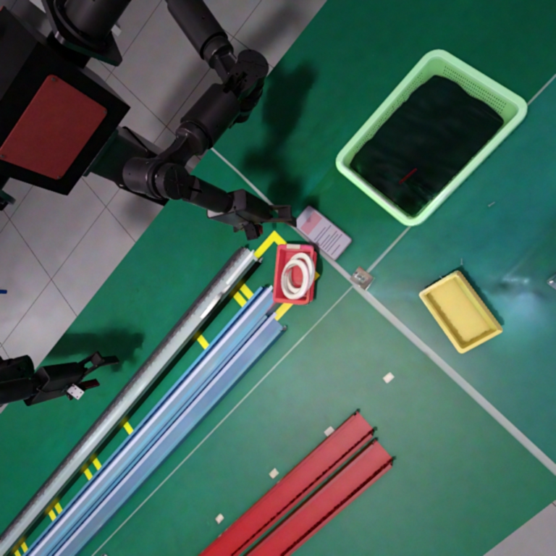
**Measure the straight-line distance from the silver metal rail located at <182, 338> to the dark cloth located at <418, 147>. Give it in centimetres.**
80.5cm

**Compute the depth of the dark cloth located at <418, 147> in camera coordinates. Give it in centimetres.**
83.7cm

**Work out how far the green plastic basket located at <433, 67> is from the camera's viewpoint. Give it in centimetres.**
84.9cm

